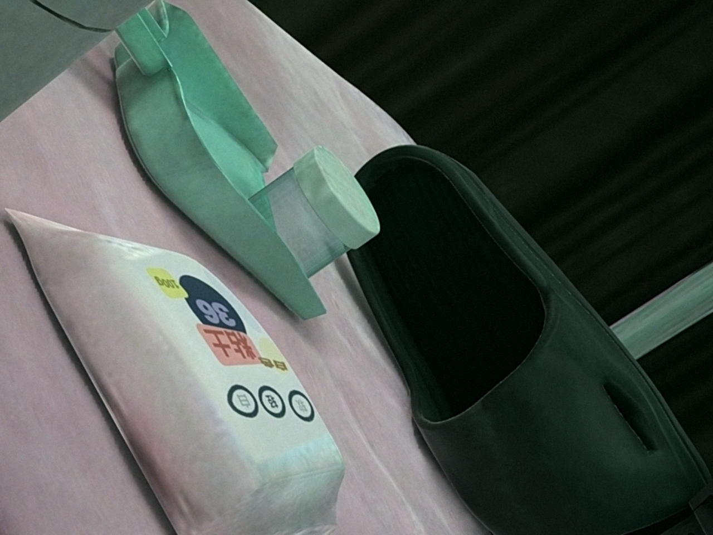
**Which is more close to camera, the white pack at pixel (163, 356) or the green dustpan at pixel (175, 94)?
1: the white pack
2: the green dustpan**
1

**How far into the scene is pixel (415, 49), counting from the camera?
1: 246 centimetres
2: 164 centimetres
3: 367 centimetres**
2

**More than 71 centimetres between the camera and pixel (557, 40)?
1: Yes
2: No**
1

